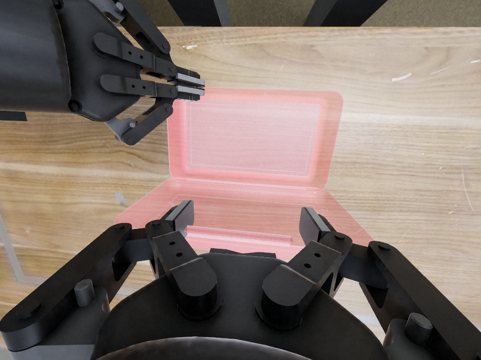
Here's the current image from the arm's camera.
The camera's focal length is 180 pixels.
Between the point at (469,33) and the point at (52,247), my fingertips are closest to the point at (469,33).
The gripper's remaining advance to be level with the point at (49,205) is 0.14 meters.
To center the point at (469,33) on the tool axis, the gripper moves 0.25 meters right and 0.17 meters up.
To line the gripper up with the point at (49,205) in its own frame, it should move 0.37 meters left and 0.07 meters down.
